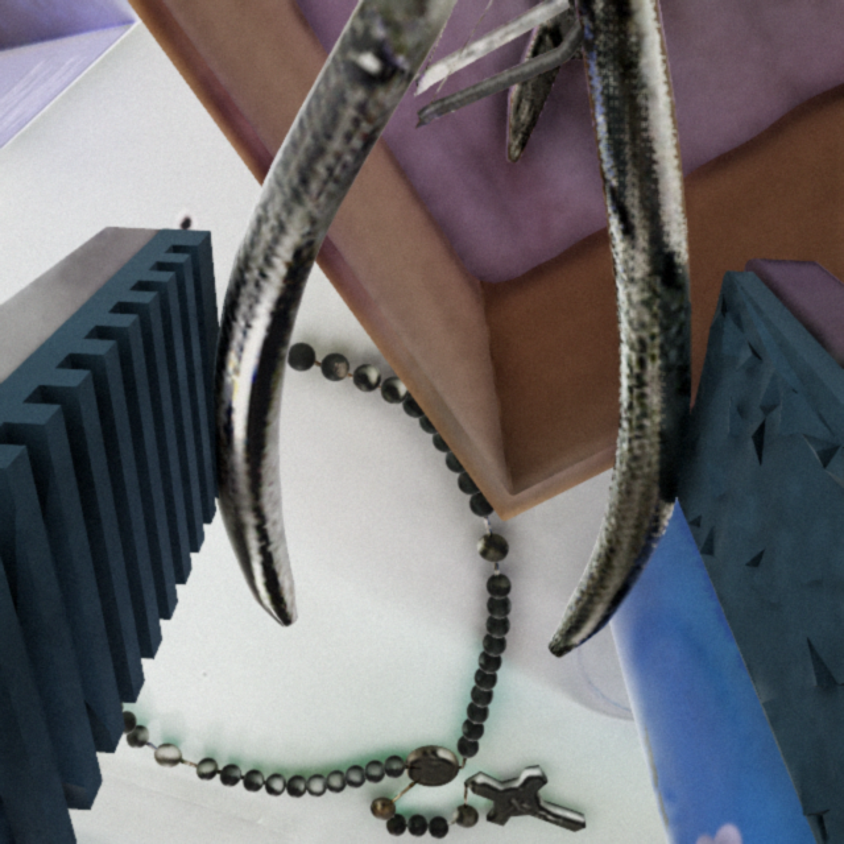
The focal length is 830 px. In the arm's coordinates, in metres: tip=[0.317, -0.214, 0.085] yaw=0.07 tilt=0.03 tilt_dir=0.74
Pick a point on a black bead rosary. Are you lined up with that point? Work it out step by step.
Black bead rosary: at (522, 793)
Going straight down, the gripper lands at: (442, 150)
Gap right in the picture ≈ 0.041 m
Gap up in the picture ≈ -0.223 m
Picture right, in the arm's axes = (cos(yaw), sin(yaw)) = (cos(0.07), sin(0.07)) = (0.998, 0.070)
Picture up, in the arm's axes = (-sin(yaw), cos(yaw)) = (-0.070, 0.998)
Move = gap right × picture right + gap up × picture up = 0.041 × (0.998, 0.070) + (-0.223) × (-0.070, 0.998) = (0.057, -0.220) m
Goal = tip + move = (0.317, -0.214) + (0.057, -0.220) = (0.374, -0.434) m
Length of the move = √(0.057² + (-0.220)²) = 0.227 m
Lined up (within 0.02 m)? 0.227 ≥ 0.02, so no
